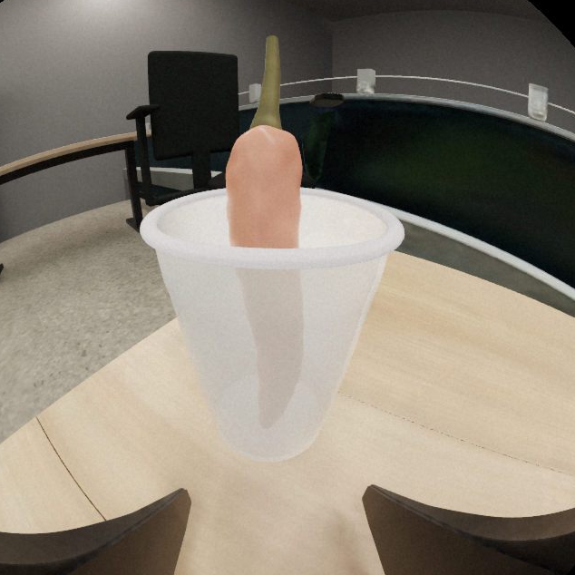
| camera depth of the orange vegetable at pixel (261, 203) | 102 millimetres |
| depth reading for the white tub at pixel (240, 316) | 68 millimetres |
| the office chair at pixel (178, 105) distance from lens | 862 millimetres |
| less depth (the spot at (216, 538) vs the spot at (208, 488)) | The spot at (216, 538) |
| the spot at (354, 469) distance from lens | 124 millimetres |
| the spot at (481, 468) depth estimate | 115 millimetres |
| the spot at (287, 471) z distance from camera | 122 millimetres |
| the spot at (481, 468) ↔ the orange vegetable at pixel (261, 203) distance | 190 millimetres |
